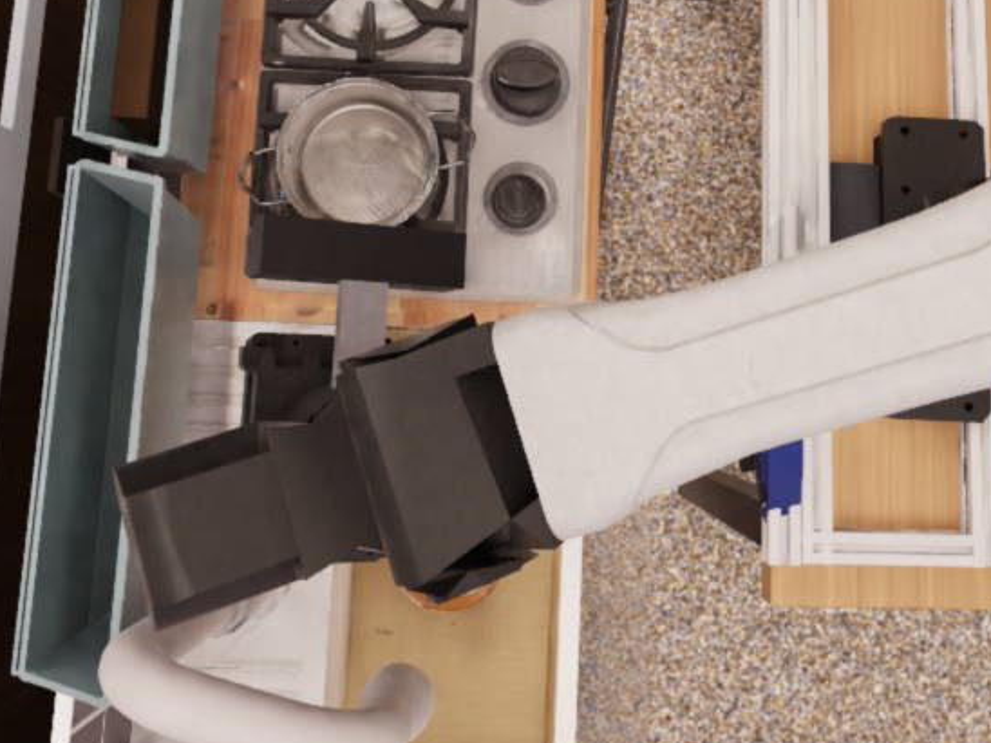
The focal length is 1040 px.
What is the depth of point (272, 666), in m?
0.643
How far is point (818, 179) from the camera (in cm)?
69.9
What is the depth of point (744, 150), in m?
1.263
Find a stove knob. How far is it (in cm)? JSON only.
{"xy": [518, 84], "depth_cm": 67.5}
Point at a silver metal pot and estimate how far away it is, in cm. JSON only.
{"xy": [369, 152], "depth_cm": 66.3}
